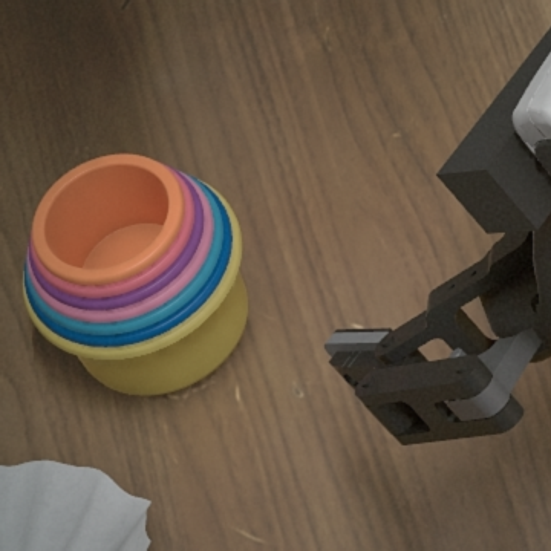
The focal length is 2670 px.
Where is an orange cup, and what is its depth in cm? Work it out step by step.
Location: (78, 213)
Edge pixels: (36, 255), (178, 184)
Apparent span = √((178 − 36)² + (255 − 184)²) = 159 px
Real span ≈ 5.9 cm
Depth = focal length × real span ÷ apparent span = 2670 × 5.9 ÷ 159 = 99.1 cm
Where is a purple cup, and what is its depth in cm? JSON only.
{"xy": [199, 216], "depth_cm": 100.5}
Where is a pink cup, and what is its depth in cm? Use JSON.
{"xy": [133, 312], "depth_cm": 99.3}
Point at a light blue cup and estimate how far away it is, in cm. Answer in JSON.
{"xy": [185, 296], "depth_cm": 99.8}
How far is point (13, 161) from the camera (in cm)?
112.8
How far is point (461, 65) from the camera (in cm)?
110.8
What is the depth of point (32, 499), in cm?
99.5
